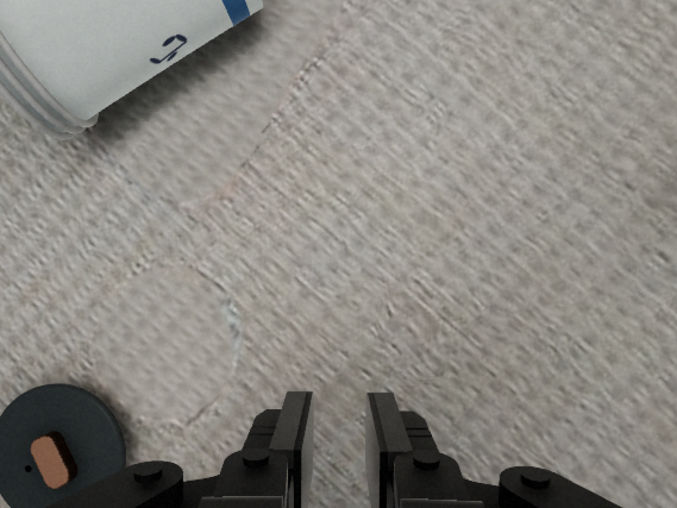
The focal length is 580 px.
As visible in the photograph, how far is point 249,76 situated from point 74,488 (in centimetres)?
18.9

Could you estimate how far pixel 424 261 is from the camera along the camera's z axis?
0.240 metres

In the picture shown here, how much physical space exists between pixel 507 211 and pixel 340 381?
99 mm

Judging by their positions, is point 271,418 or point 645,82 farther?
point 645,82

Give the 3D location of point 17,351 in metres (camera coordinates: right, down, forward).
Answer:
(-0.144, 0.044, 0.257)

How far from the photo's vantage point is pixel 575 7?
23.5 centimetres

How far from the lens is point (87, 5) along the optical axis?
194mm

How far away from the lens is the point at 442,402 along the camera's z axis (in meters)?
0.238

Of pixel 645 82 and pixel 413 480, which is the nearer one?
pixel 413 480

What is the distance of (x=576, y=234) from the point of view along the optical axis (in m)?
0.234

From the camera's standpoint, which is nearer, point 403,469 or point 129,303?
point 403,469

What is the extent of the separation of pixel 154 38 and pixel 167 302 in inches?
4.28

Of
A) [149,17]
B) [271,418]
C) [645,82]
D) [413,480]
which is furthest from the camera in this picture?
[645,82]

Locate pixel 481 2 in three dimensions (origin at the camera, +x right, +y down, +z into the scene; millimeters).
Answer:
(59, -105, 239)

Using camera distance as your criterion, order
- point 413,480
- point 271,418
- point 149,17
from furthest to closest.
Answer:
1. point 149,17
2. point 271,418
3. point 413,480

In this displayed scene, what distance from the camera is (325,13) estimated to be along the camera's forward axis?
246mm

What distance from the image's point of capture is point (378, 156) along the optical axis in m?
0.242

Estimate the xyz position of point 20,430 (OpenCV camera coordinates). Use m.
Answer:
(-0.135, 0.075, 0.243)

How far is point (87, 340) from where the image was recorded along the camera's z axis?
25.4 cm

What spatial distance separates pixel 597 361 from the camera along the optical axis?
233 mm

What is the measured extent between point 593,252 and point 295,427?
0.160m

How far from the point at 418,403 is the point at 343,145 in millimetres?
112

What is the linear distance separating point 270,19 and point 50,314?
0.535ft
